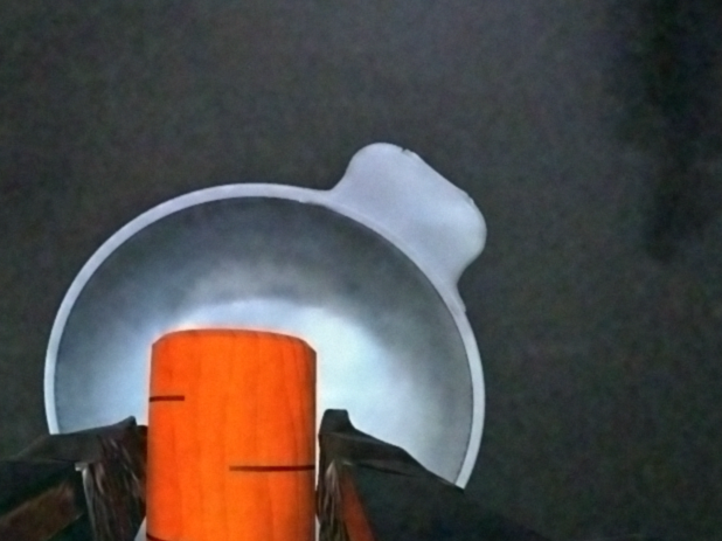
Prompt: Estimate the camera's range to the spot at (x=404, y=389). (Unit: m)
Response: 0.191 m

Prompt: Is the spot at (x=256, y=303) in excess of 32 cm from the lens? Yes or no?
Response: No

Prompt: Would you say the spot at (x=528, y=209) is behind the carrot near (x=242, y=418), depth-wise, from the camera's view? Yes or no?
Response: Yes

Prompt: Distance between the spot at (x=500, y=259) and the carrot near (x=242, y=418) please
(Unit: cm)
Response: 13.6 cm

